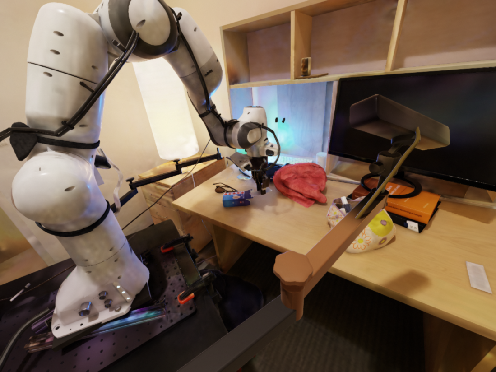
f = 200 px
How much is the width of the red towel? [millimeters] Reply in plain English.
231mm
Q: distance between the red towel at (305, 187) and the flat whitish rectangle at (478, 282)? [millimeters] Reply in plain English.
I get 551mm.
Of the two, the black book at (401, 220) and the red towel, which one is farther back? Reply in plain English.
My answer is the red towel.
